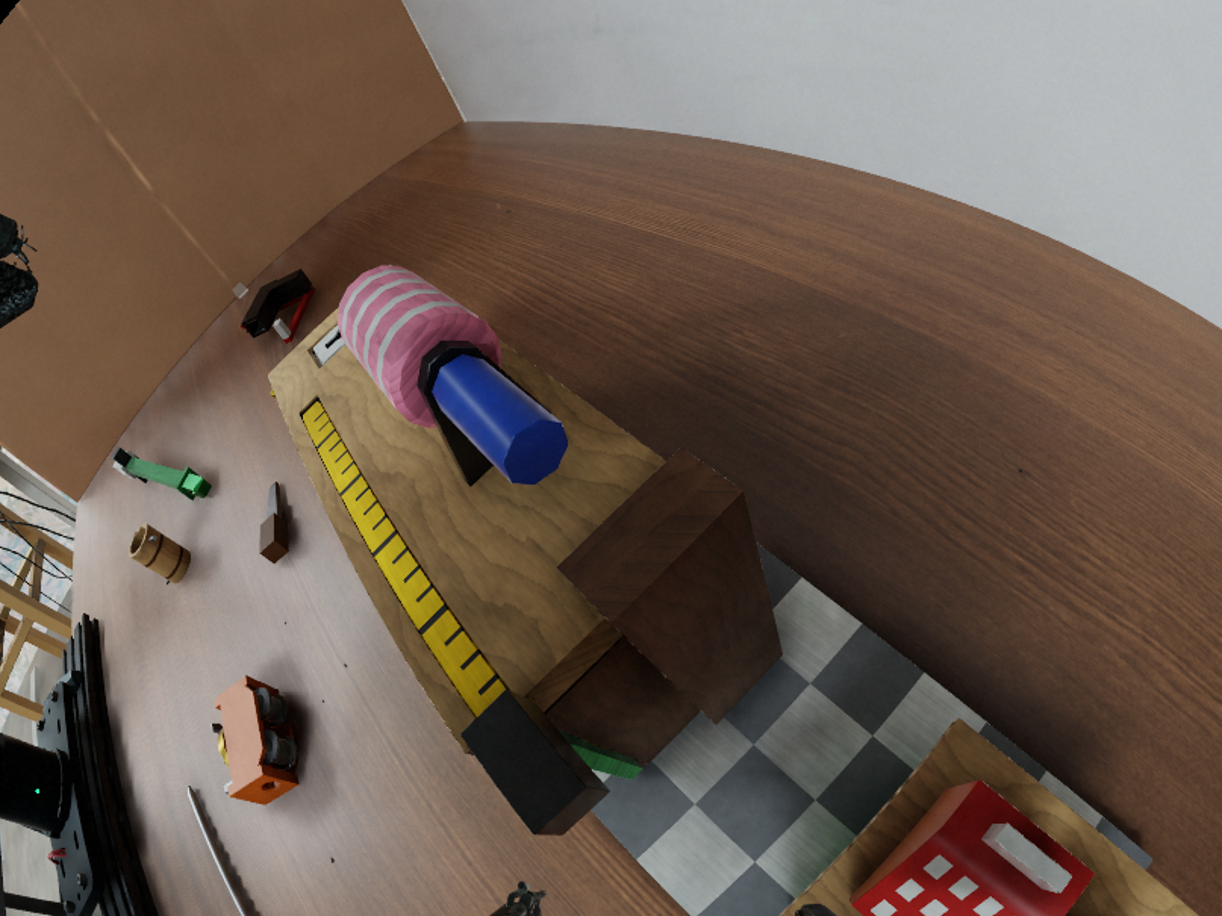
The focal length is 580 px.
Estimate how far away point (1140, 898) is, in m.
0.092
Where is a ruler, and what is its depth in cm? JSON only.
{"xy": [524, 730], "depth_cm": 10.3}
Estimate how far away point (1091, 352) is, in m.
0.248
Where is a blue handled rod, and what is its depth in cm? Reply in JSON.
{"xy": [529, 454], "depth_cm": 10.7}
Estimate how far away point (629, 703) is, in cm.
15.5
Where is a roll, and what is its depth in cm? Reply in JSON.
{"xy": [405, 315], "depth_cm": 12.1}
